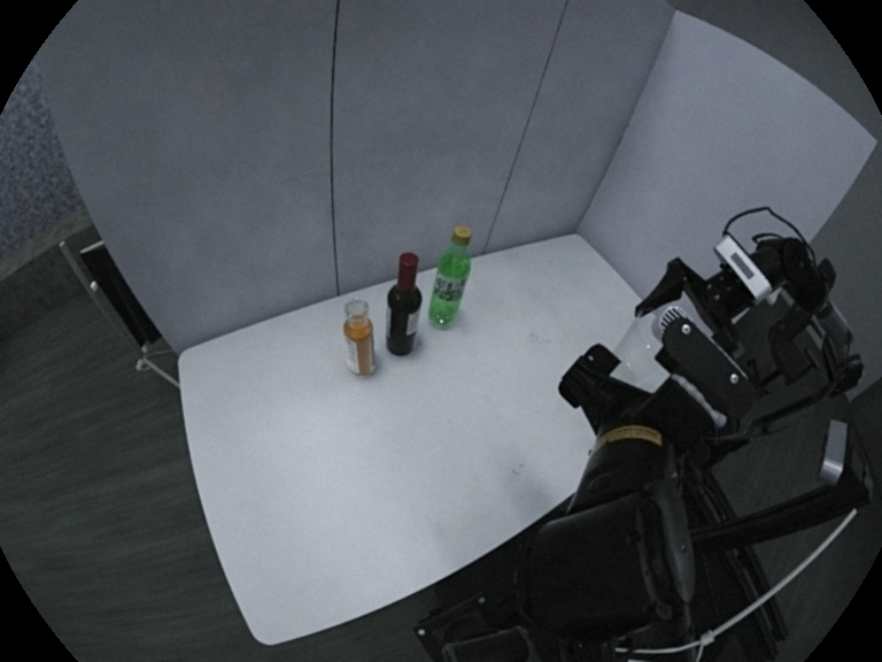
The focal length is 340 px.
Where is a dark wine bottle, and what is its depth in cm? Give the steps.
Pixel: (396, 330)
Opposite edges: (387, 303), (421, 305)
Apparent span = sqrt((421 - 387)^2 + (305 - 303)^2) = 34 px
Actual span ≈ 5.8 cm
Depth = focal length * actual span / apparent span = 340 * 5.8 / 34 = 58.0 cm
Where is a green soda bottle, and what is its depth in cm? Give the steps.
Pixel: (453, 277)
Opposite edges: (435, 272), (467, 280)
Apparent span = sqrt((467 - 435)^2 + (280 - 272)^2) = 33 px
Actual span ≈ 6.1 cm
Depth = focal length * actual span / apparent span = 340 * 6.1 / 33 = 62.8 cm
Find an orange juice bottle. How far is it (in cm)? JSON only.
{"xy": [354, 345], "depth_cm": 53.8}
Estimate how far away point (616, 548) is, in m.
0.087
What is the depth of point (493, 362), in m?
0.695
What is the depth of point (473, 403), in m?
0.633
